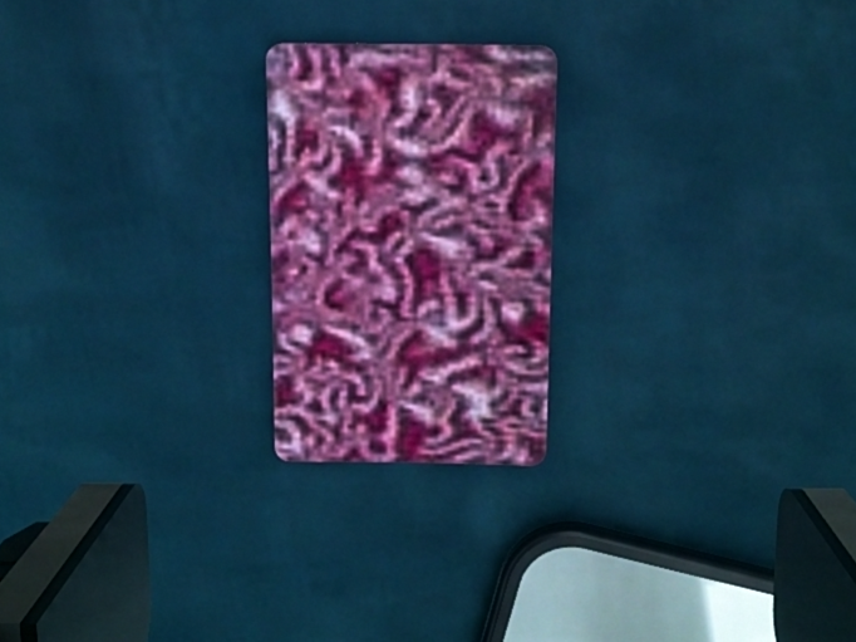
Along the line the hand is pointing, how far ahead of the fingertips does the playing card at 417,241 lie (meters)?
Roughly 0.094 m.
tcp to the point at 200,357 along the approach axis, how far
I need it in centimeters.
Roughly 9.6 cm.
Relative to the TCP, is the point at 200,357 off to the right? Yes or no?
No.
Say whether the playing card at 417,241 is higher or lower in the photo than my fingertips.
Higher.
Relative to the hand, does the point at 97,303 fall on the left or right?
Left.
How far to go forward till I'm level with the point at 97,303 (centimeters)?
Roughly 9.6 cm.
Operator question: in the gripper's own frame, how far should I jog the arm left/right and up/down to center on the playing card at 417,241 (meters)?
Left: 0.009 m, then up: 0.021 m.
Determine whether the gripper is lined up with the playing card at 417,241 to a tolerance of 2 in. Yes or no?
Yes.
